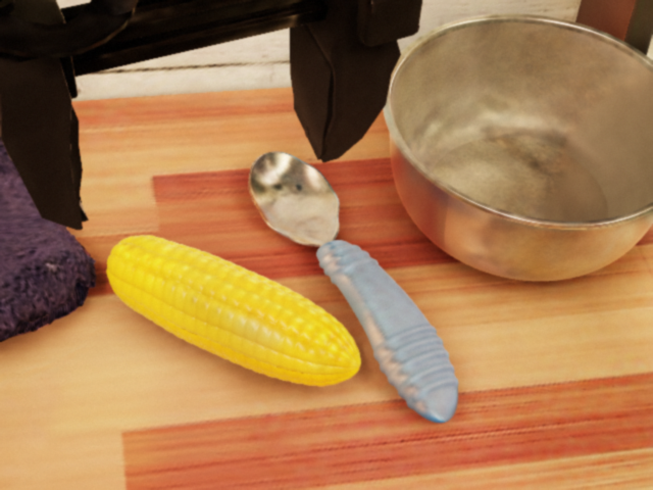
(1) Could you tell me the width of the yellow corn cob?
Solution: It measures about 3.0 centimetres.
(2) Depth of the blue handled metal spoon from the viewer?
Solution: It's roughly 41.7 centimetres from the lens.
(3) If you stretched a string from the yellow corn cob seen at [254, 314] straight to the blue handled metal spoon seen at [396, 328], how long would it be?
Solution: Estimated: 5.1 centimetres.
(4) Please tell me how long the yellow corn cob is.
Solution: About 9.4 centimetres.
